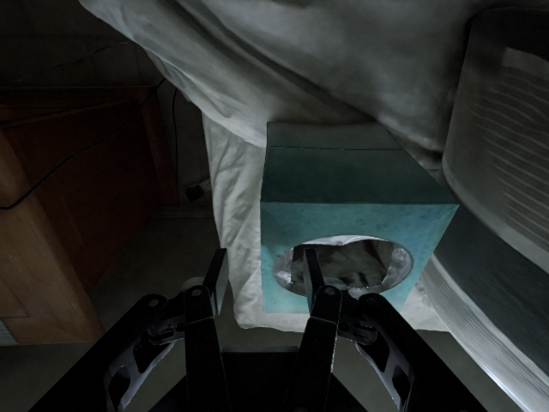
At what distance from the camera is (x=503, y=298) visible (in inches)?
6.53

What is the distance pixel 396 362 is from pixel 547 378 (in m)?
0.15

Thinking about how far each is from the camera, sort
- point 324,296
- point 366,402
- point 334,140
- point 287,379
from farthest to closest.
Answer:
point 366,402 → point 334,140 → point 324,296 → point 287,379

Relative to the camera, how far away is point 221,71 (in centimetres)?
22.2

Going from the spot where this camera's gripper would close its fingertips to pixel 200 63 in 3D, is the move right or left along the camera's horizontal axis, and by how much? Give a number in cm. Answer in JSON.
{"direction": "left", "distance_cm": 6.2}

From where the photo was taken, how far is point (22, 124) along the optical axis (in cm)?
38.4

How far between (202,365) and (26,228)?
0.41 metres

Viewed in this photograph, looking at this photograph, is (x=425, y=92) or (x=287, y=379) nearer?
(x=287, y=379)

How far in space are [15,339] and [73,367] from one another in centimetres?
56.9

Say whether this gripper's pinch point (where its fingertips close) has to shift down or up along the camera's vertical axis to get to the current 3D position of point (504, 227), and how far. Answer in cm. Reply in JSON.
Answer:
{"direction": "up", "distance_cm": 2.1}

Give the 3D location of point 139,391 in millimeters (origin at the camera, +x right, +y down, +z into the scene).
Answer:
(-247, 340, 454)

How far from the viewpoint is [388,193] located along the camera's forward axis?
140mm

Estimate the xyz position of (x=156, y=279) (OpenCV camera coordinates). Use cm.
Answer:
(-33.0, 20.5, 69.4)

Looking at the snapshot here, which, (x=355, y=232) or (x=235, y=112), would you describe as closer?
(x=355, y=232)

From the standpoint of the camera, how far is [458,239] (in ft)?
0.65

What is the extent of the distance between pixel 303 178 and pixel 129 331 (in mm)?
114

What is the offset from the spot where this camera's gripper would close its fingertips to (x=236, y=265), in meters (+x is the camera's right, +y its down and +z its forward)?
(-0.052, 0.055, 0.207)

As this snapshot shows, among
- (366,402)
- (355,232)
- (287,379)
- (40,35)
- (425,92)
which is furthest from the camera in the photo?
(40,35)

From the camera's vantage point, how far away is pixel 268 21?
20.0cm

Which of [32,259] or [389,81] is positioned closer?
[389,81]

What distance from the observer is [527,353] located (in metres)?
0.16

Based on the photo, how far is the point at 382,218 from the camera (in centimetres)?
14.0

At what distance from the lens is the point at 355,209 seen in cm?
13.6

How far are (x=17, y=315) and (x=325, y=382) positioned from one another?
57.9 centimetres

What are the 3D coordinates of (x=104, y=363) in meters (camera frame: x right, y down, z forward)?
(-0.060, 0.055, 0.087)

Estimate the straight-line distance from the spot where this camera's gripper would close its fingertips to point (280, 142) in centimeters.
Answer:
8.9

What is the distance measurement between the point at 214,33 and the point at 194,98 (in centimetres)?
6.6
